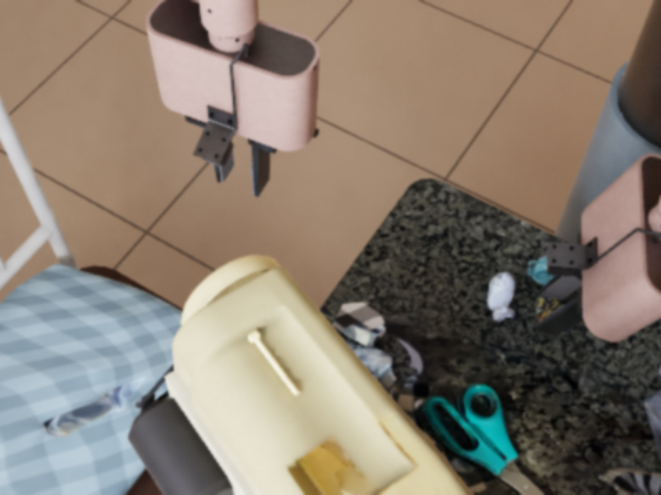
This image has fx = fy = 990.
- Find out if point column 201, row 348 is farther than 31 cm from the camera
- Yep
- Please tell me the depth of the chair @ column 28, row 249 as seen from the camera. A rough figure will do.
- Roughly 132 cm.
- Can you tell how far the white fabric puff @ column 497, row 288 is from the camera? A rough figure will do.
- Estimated at 104 cm.
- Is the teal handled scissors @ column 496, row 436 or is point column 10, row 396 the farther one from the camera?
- I'd go with point column 10, row 396.
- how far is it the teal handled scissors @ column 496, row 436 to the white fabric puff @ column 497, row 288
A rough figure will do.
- It comes to 16 cm.
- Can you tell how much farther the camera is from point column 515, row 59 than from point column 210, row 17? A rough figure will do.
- Close to 154 cm.
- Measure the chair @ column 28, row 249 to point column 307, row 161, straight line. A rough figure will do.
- Just about 91 cm.
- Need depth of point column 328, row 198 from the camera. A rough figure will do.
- 208 cm or so.
